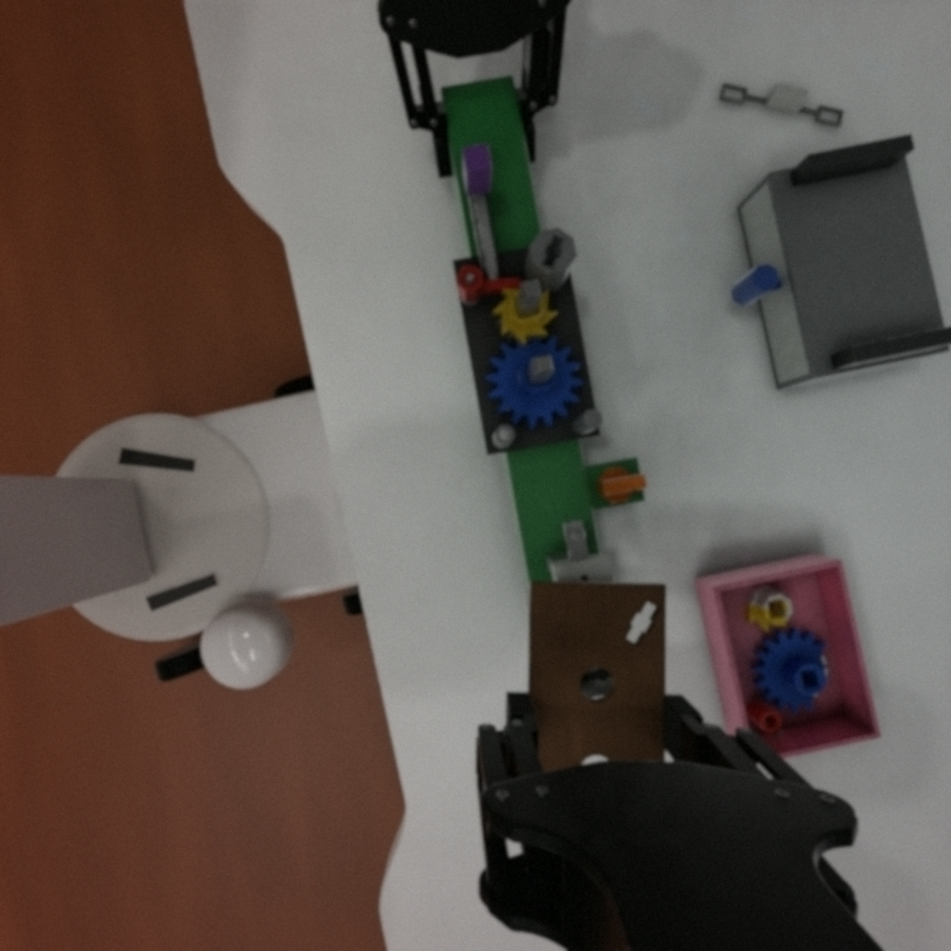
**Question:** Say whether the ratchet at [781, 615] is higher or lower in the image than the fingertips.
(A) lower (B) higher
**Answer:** B

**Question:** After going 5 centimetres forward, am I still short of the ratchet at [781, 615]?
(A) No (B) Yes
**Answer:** B

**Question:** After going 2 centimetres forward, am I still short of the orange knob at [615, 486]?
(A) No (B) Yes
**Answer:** B

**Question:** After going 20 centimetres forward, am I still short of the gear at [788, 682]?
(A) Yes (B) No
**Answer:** B

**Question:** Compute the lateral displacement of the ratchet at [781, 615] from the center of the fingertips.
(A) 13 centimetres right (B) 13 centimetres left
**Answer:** A

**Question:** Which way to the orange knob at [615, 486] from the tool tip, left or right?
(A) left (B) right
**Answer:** B

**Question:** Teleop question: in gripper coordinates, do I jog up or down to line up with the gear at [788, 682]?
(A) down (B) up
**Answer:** A

